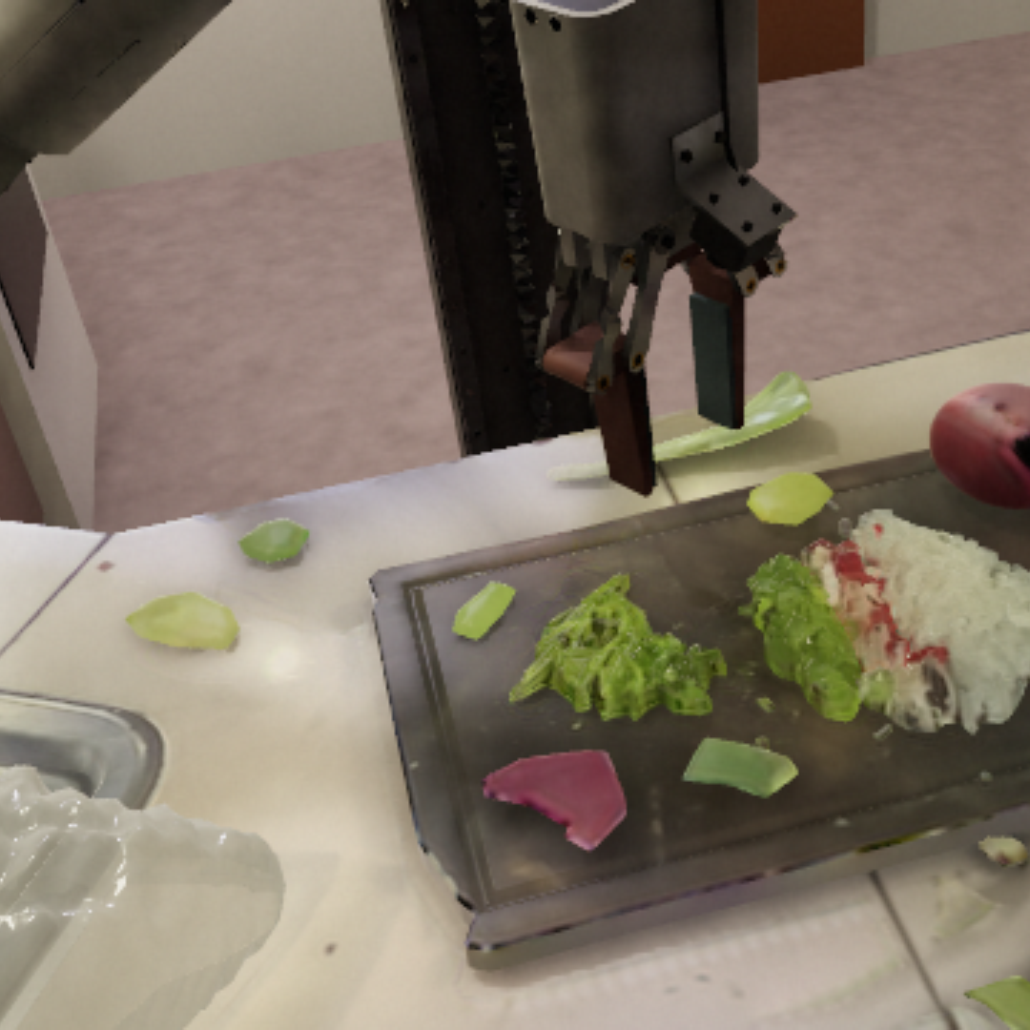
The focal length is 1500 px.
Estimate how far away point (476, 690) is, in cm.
58.6
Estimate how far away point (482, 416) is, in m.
1.244
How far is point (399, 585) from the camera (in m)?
0.640
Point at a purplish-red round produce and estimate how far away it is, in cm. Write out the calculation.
Pixel: (982, 436)
Edge pixels: (1011, 383), (1011, 508)
Span in pixels = 508 − 383 = 125 px
Real span ≈ 5.3 cm
Distance = focal length × real span ÷ span in pixels = 1500 × 5.3 ÷ 125 = 63.6 cm
